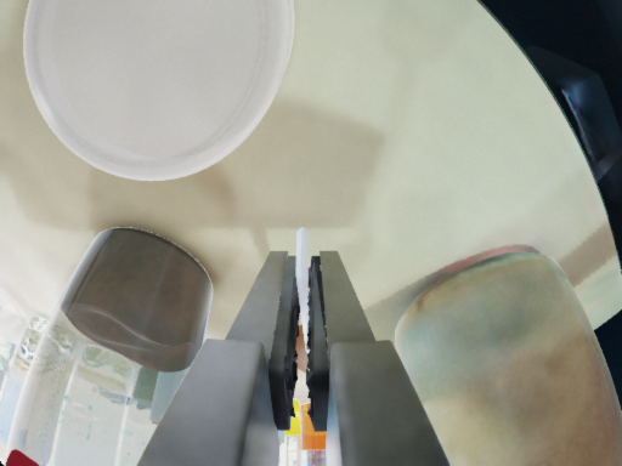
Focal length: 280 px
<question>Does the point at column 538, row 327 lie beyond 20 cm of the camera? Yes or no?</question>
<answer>No.</answer>
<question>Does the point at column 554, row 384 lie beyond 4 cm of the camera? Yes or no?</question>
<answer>Yes.</answer>
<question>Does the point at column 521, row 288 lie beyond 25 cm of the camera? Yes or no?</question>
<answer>No.</answer>
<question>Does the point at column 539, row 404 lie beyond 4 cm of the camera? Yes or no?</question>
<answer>Yes.</answer>
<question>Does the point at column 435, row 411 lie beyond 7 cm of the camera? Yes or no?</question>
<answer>Yes.</answer>
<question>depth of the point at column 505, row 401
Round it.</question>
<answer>0.09 m.</answer>
